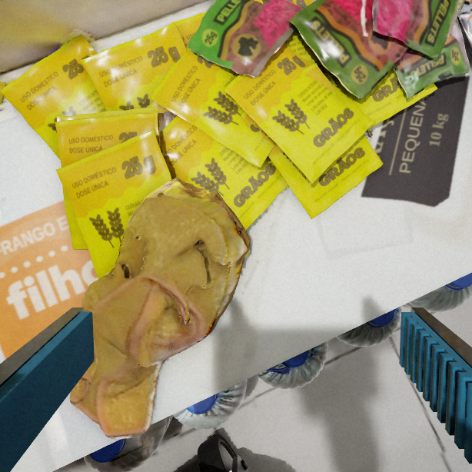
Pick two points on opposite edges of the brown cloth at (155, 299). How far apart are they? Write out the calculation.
True size ≈ 19.6 cm
Edges: (86, 416), (219, 194)
Size in the image = sqrt((219 - 86)^2 + (416 - 194)^2) = 259 px
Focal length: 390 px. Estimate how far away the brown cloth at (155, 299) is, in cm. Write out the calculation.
Distance from the camera = focal length * true size / size in the image = 390 * 19.6 / 259 = 29.5 cm
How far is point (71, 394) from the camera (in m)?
0.301
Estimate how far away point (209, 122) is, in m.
0.314
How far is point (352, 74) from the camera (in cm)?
32.1
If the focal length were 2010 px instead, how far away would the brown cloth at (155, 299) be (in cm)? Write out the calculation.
Distance from the camera = focal length * true size / size in the image = 2010 * 19.6 / 259 = 152.1 cm
